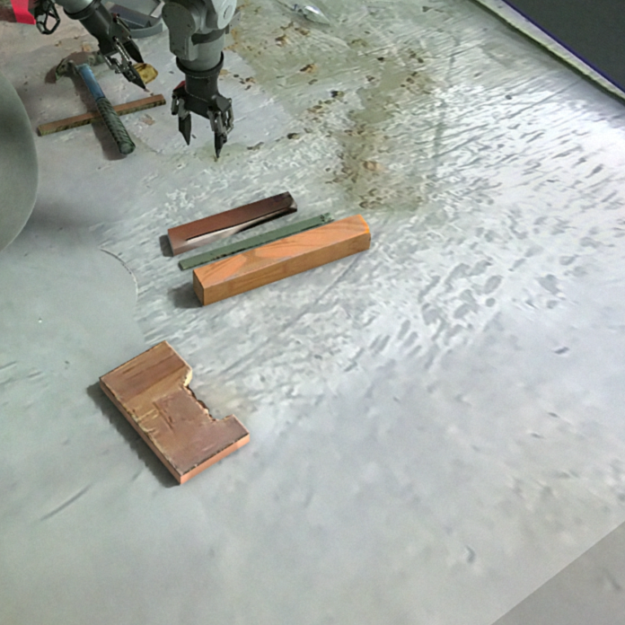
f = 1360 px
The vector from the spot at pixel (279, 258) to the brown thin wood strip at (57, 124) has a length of 53 centimeters.
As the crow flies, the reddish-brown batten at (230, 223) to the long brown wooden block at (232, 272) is 14 centimeters.
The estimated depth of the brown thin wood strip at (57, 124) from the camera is 245 centimeters.
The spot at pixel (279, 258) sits 222 centimeters from the camera.
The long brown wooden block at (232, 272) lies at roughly 220 centimeters from the camera.
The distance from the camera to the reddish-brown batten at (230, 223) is 231 centimeters.
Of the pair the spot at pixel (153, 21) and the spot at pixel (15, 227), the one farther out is the spot at pixel (153, 21).
